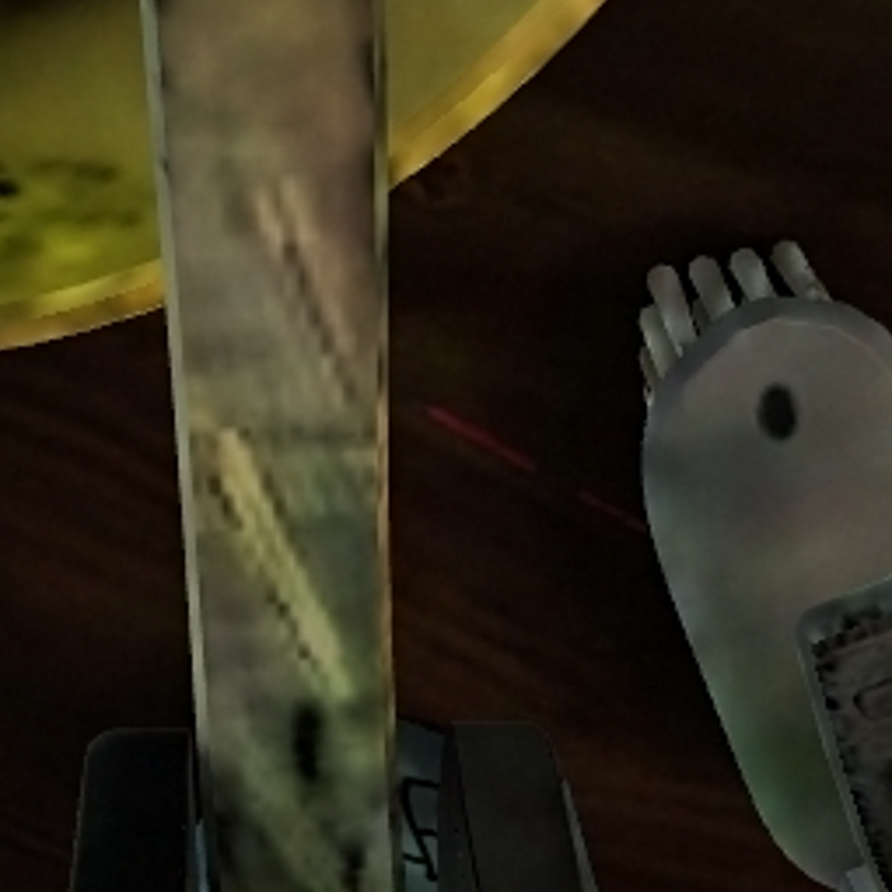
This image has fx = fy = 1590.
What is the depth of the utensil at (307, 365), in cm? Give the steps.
Real span: about 1.2 cm
Opposite edges: (171, 370), (387, 363)
Span in pixels = sqrt((387 - 171)^2 + (370 - 363)^2) = 216 px
Depth = focal length * real span / span in pixels = 1590 * 1.2 / 216 = 8.8 cm
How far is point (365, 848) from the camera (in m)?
0.103
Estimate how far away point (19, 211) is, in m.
0.150
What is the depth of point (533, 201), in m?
0.208
